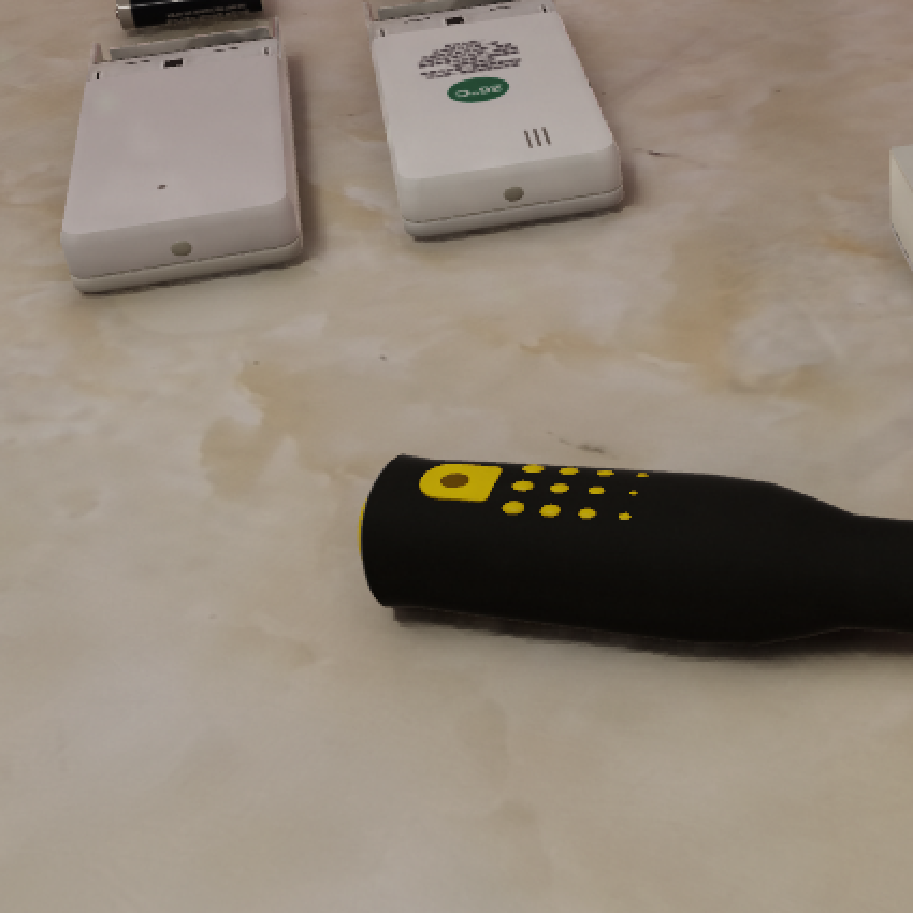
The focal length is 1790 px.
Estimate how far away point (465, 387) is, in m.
0.369
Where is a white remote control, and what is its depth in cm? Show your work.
Position in the image: (473, 114)
Edge pixels: (384, 122), (590, 88)
Span in the image = √((590 - 384)² + (122 - 88)²) = 209 px
True span ≈ 5.2 cm
Depth = focal length × true span / span in the image = 1790 × 5.2 / 209 = 44.5 cm
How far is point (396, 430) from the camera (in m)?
0.357
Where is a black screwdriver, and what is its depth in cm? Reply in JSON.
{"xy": [533, 529], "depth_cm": 28.8}
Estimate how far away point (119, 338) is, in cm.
39.6
